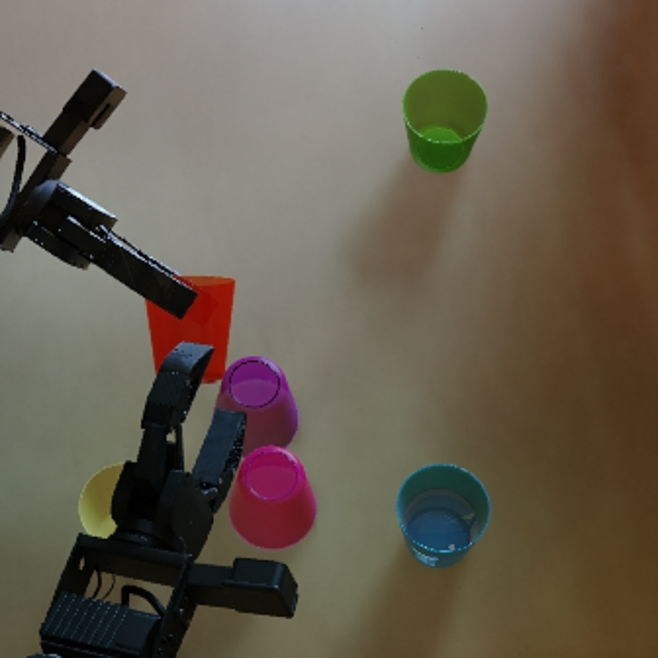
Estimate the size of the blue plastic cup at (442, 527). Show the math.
True size ~ 8.9 cm
Opposite edges: (442, 464), (442, 567)
Size in pixels = 567 - 464 = 103 px
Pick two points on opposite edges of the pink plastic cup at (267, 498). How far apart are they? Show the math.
True size ~ 7.4 cm
Opposite edges: (229, 498), (314, 498)
Size in pixels = 314 - 229 = 85 px
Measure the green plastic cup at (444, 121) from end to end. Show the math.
True size ~ 9.7 cm
Opposite edges: (444, 69), (444, 171)
Size in pixels = 171 - 69 = 102 px
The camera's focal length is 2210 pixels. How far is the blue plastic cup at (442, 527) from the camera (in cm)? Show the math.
Depth = focal length * true size / size in pixels = 2210 * 8.9 / 103 = 191.0 cm
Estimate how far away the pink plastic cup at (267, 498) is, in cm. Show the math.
Depth = focal length * true size / size in pixels = 2210 * 7.4 / 85 = 192.4 cm
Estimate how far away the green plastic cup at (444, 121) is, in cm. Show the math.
Depth = focal length * true size / size in pixels = 2210 * 9.7 / 102 = 210.2 cm
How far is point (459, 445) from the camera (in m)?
1.96
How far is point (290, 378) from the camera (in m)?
2.01
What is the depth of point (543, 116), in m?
2.09
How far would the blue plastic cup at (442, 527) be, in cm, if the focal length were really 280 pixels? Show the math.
Depth = focal length * true size / size in pixels = 280 * 8.9 / 103 = 24.2 cm
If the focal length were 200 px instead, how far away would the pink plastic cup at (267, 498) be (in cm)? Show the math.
Depth = focal length * true size / size in pixels = 200 * 7.4 / 85 = 17.4 cm
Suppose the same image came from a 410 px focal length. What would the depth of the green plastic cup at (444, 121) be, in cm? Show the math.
Depth = focal length * true size / size in pixels = 410 * 9.7 / 102 = 39.0 cm
